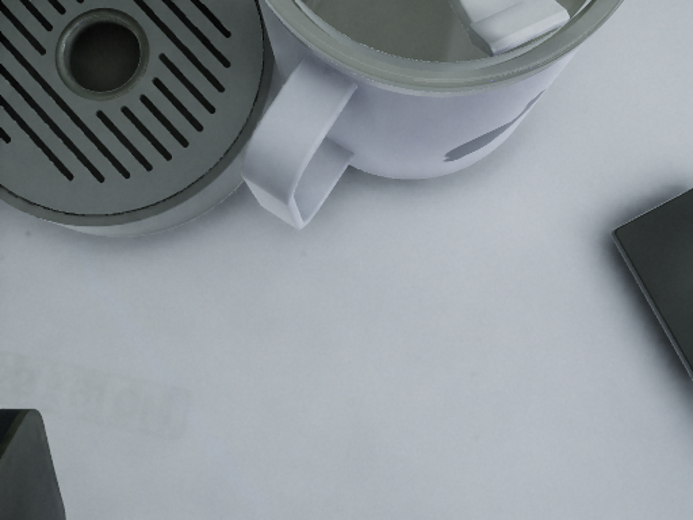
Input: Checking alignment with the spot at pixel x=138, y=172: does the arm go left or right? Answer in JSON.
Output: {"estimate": "left"}
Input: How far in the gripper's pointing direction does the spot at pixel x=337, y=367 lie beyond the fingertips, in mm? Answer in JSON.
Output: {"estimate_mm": 119}
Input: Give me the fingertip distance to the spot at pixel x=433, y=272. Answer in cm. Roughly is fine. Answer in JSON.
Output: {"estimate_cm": 15}
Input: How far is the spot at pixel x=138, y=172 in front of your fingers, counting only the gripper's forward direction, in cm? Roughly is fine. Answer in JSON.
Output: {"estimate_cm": 13}
